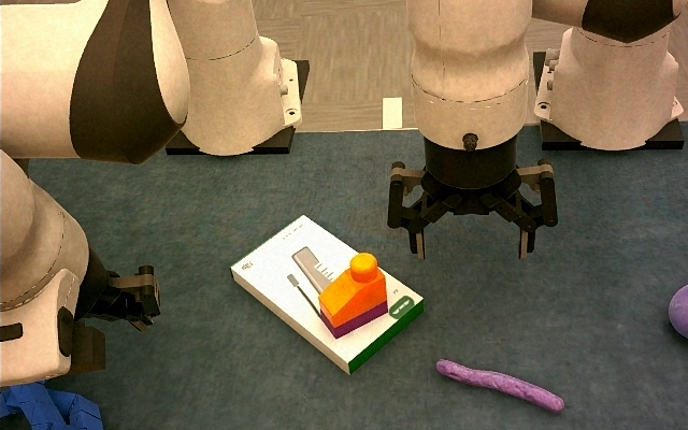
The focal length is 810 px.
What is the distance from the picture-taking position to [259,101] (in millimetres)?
1057

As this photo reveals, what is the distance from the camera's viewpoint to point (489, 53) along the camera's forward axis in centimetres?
55.3

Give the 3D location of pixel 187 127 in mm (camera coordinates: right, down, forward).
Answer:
(-212, -119, 1095)

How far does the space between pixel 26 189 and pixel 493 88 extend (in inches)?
12.56

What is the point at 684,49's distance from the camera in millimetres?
2413

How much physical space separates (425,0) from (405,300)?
39.2 cm

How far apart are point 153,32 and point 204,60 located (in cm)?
52.6

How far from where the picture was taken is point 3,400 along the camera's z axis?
31.84 inches

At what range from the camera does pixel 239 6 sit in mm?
971

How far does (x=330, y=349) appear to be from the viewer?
0.820m

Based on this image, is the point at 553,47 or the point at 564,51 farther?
the point at 553,47

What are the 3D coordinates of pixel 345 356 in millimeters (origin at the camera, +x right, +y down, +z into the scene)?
(2, 142, 811)

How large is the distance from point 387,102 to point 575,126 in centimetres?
29.7

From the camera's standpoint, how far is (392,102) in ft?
3.930

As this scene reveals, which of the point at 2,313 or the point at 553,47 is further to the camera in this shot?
the point at 553,47

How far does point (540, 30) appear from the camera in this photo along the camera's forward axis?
100.95 inches

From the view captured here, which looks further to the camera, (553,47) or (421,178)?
(553,47)
